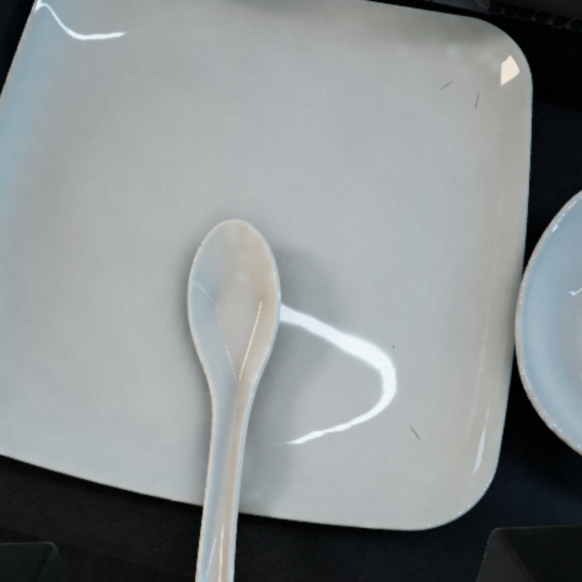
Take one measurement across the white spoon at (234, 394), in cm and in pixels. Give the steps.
Physical size ≈ 13.8 cm
Endpoints: (234, 218), (234, 574)
Apparent size = 574 - 218 = 356 px
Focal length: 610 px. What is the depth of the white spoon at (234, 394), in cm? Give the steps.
Depth = focal length × physical size / apparent size = 610 × 13.8 / 356 = 23.6 cm
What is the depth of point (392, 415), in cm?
25.3
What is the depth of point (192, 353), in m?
0.259
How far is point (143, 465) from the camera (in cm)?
24.2
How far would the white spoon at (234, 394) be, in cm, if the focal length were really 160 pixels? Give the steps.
Depth = focal length × physical size / apparent size = 160 × 13.8 / 356 = 6.2 cm
